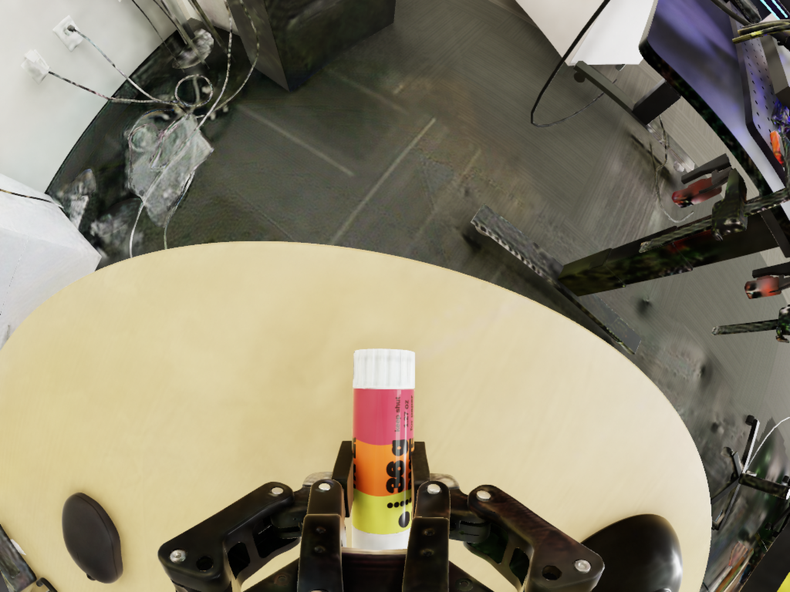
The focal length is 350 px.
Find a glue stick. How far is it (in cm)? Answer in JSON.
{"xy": [379, 496], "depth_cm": 13.4}
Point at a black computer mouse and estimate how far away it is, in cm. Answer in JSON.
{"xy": [92, 526], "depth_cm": 16.2}
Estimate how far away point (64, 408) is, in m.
0.188
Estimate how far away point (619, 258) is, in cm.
59.1
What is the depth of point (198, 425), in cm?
19.9
